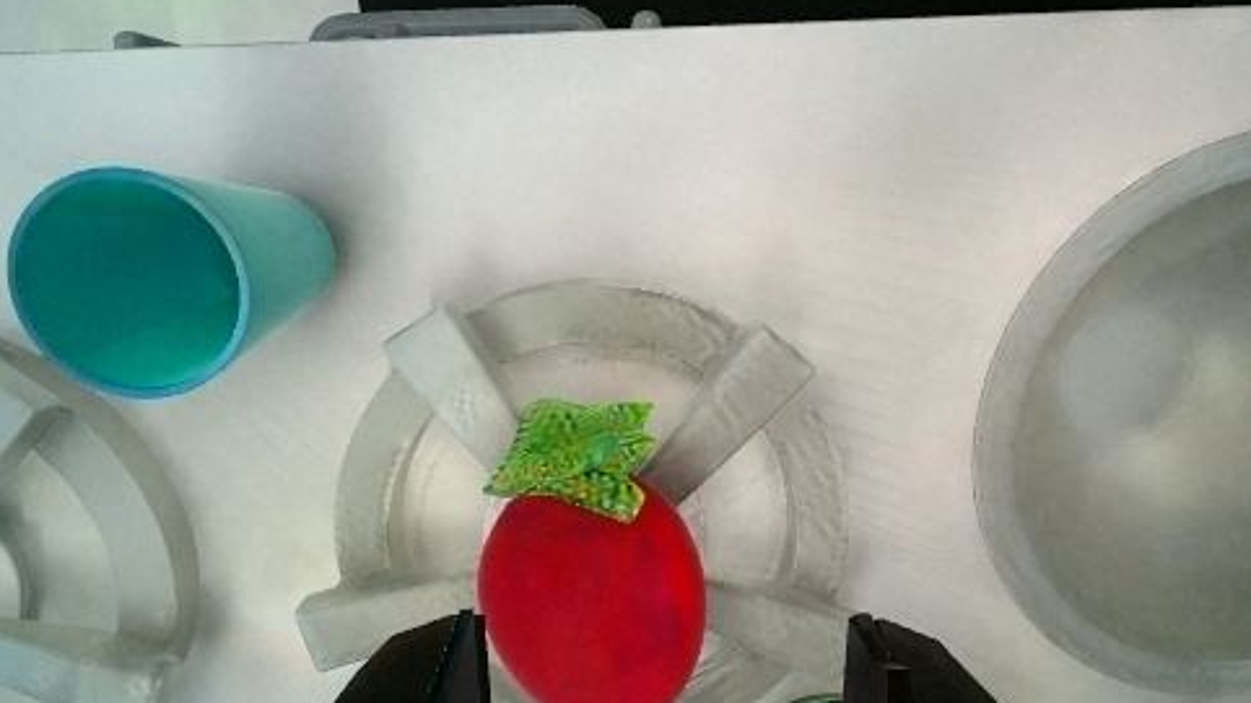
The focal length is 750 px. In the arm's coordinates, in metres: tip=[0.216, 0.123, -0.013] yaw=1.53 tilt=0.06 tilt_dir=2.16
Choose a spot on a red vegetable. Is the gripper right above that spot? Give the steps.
Red vegetable: at (564, 533)
Going straight down, the gripper lands at: (656, 557)
Offset right in the image ≈ -0.018 m
Offset up in the image ≈ 0.005 m
Image right, in the arm's axes = (cos(yaw), sin(yaw)) = (cos(1.53), sin(1.53)) = (0.041, 0.999)
Image up, in the arm's axes = (-sin(yaw), cos(yaw)) = (-0.999, 0.041)
Move = offset right * image right + offset up * image up = -0.018 * (0.041, 0.999) + 0.005 * (-0.999, 0.041) = (-0.006, -0.018) m
Goal = tip + move = (0.216, 0.123) + (-0.006, -0.018) = (0.210, 0.105) m
Distance to move = sqrt((-0.006)^2 + (-0.018)^2) = 0.019 m
Lined up (within 0.02 m)? 0.019 < 0.02, so yes
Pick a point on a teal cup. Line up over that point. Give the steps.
Teal cup: at (149, 297)
Going straight down, the gripper lands at: (656, 557)
Offset right in the image ≈ -0.104 m
Offset up in the image ≈ 0.048 m
Image right, in the arm's axes = (cos(yaw), sin(yaw)) = (cos(1.53), sin(1.53)) = (0.041, 0.999)
Image up, in the arm's axes = (-sin(yaw), cos(yaw)) = (-0.999, 0.041)
Move = offset right * image right + offset up * image up = -0.104 * (0.041, 0.999) + 0.048 * (-0.999, 0.041) = (-0.052, -0.102) m
Goal = tip + move = (0.216, 0.123) + (-0.052, -0.102) = (0.164, 0.021) m
Distance to move = sqrt((-0.052)^2 + (-0.102)^2) = 0.114 m
Lined up already (within 0.02 m)? 0.114 >= 0.02, so no
